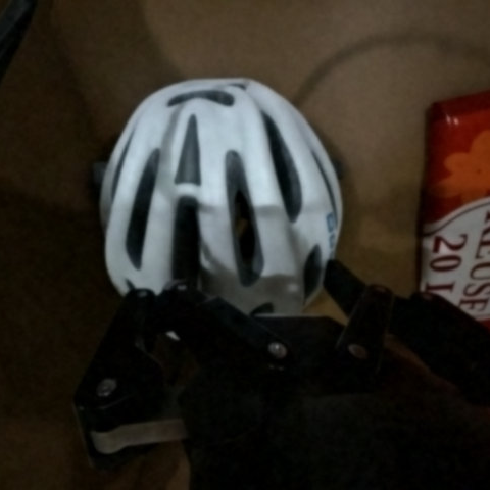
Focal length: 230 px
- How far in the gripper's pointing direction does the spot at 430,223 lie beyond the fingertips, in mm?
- about 59 millimeters
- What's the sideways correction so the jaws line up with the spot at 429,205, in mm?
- right 171 millimeters
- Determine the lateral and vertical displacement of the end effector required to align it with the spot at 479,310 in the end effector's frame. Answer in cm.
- right 25.9 centimeters / down 8.4 centimeters
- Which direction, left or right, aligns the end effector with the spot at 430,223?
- right
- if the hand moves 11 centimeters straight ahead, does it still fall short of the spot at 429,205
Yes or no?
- no
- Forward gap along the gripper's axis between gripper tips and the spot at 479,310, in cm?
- about 5.5 centimeters
